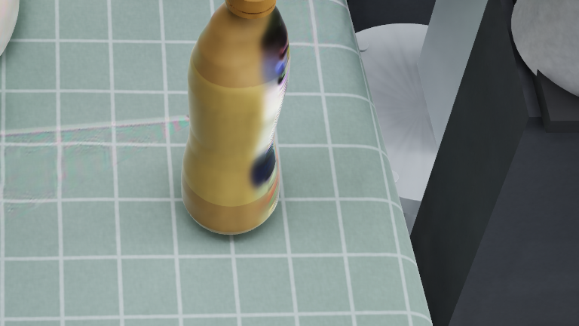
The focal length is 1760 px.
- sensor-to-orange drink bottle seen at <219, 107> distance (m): 1.10
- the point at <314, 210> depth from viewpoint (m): 1.23
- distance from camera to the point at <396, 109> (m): 1.81
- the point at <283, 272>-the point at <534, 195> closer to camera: point at <283, 272>
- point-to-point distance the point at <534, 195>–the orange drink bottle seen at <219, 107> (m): 0.39
